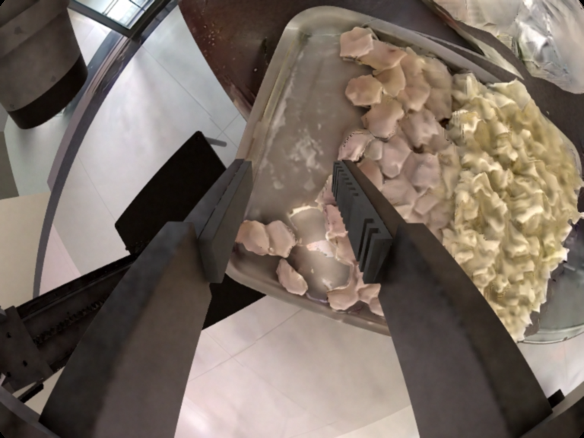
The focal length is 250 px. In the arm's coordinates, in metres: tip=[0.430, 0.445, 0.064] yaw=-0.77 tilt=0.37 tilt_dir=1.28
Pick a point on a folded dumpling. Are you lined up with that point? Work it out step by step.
Folded dumpling: pixel (248, 235)
Going straight down, the gripper lands at: (315, 174)
Offset right in the picture ~ -0.055 m
Offset up in the picture ~ -0.051 m
Picture right, in the arm's axes = (cos(yaw), sin(yaw)) = (cos(-0.77), sin(-0.77)) = (0.718, -0.696)
Picture up, in the arm's axes = (-sin(yaw), cos(yaw)) = (0.696, 0.718)
Move = offset right * picture right + offset up * picture up = -0.055 * (0.718, -0.696) + (-0.051) * (0.696, 0.718) = (-0.075, 0.002) m
New position = tip + move = (0.430, 0.445) + (-0.075, 0.002) = (0.355, 0.447) m
Length of the move = sqrt((-0.075)**2 + 0.002**2) = 0.075 m
Lined up (within 0.02 m)? 0.075 >= 0.02, so no
